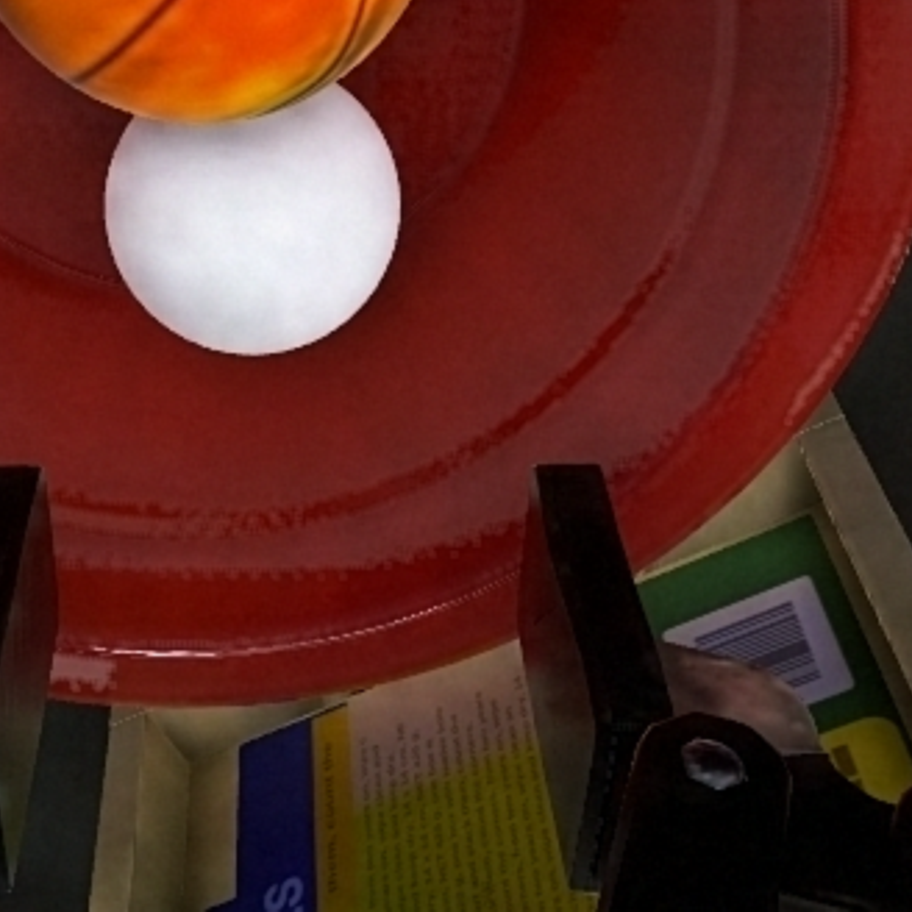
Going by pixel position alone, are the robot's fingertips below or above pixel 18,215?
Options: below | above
below
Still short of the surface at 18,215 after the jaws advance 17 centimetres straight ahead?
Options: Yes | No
No
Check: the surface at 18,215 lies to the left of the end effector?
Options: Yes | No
Yes
